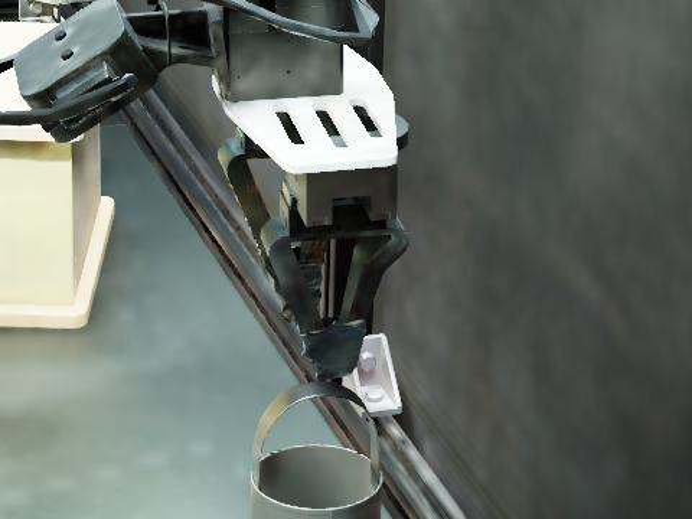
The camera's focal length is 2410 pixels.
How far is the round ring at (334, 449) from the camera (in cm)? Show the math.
True size ~ 5.4 cm
Edge pixels: (252, 449), (379, 449)
Apparent size = 379 - 252 = 127 px
Distance from the camera = focal length * true size / apparent size = 2410 * 5.4 / 127 = 102.5 cm
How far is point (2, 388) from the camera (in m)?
1.148
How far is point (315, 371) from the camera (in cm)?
114.2
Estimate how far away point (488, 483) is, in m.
1.011
